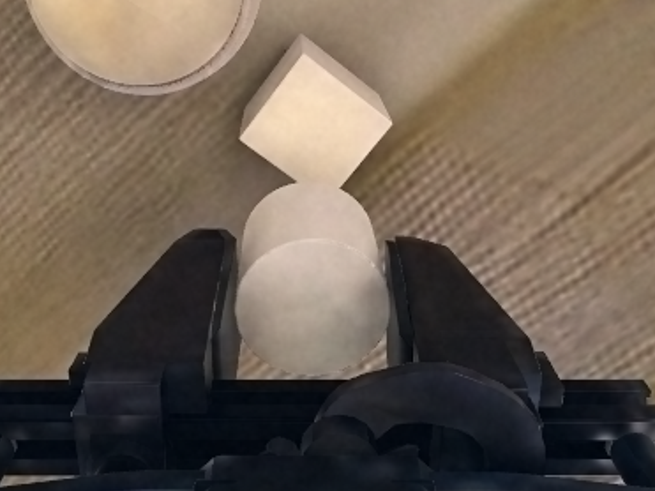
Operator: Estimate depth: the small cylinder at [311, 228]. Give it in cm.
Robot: 13.0 cm
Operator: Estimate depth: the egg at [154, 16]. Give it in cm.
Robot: 12.7 cm
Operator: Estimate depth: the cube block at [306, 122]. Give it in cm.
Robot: 18.5 cm
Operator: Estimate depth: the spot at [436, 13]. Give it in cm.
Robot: 20.3 cm
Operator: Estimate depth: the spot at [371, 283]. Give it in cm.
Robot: 13.0 cm
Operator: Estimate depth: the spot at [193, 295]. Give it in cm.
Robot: 11.5 cm
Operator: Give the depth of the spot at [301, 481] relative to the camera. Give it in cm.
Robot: 8.3 cm
